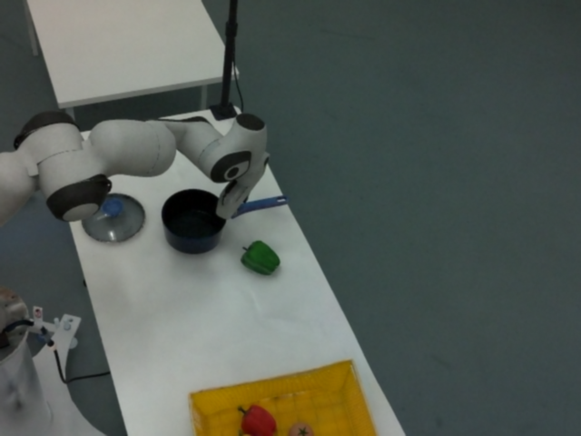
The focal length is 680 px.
Please tell me the depth of the surface at <150, 343> as seen from the camera. Use feet. Reply in plain English.
The surface at <150, 343> sits 5.5 feet from the camera.
camera to the green bell pepper located at <255, 257> distance pls
Use feet. Reply in plain English.
The green bell pepper located at <255, 257> lies at roughly 5.9 feet from the camera.
Find the depth of the dark blue pot located at <192, 207>. Use feet. Reply in plain English.
The distance between the lens and the dark blue pot located at <192, 207> is 6.3 feet.
From the camera's viewpoint, is the red bell pepper located at <252, 417> closer in than the surface at <156, 266>? Return a boolean.
True
Tell which is farther away: the surface at <179, 424> or the surface at <110, 97>. Reply in plain English.
Out of the surface at <179, 424> and the surface at <110, 97>, the one further from the camera is the surface at <110, 97>.
How far away does the surface at <452, 435> sit from the point where this was shot? Use feet. Reply in plain English.
The distance from the camera to the surface at <452, 435> is 8.0 feet.
Tell me the distance between the green bell pepper located at <255, 257> and the red bell pepper located at <252, 417>. Use feet. Reply in plain English.
A straight line from the green bell pepper located at <255, 257> to the red bell pepper located at <252, 417> would be 1.4 feet long.
